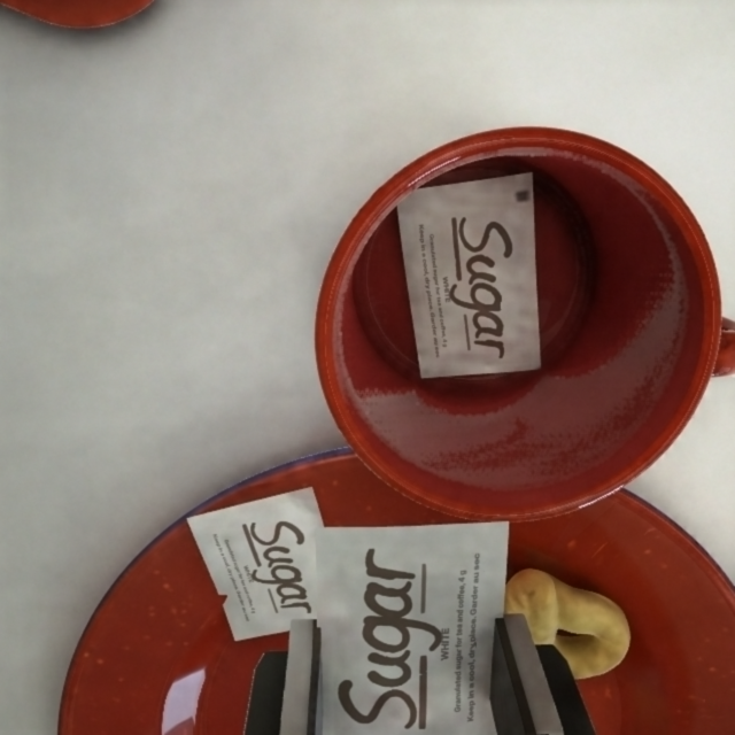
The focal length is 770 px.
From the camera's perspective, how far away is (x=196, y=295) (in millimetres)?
250

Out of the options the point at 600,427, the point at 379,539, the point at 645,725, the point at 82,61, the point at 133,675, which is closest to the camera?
the point at 379,539

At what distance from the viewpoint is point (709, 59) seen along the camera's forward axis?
0.755ft

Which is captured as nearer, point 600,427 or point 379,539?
point 379,539

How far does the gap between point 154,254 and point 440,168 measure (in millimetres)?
119

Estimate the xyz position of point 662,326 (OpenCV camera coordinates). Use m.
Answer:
(0.073, -0.010, 0.191)

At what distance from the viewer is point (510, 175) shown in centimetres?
23.8

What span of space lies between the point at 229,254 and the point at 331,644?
13.3 cm

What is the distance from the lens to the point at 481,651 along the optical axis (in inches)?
6.41

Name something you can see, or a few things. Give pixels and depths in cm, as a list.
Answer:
- white packet (442, 256): 23.7 cm

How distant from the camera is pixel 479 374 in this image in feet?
0.84

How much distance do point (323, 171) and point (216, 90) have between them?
0.04m

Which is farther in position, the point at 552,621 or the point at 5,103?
the point at 552,621

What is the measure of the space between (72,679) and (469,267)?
0.635 ft

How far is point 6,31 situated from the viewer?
0.743 ft

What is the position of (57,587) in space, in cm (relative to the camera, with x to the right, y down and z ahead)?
(-11.3, 8.0, 28.0)

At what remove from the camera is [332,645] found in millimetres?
158

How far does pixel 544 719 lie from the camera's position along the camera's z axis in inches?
5.20
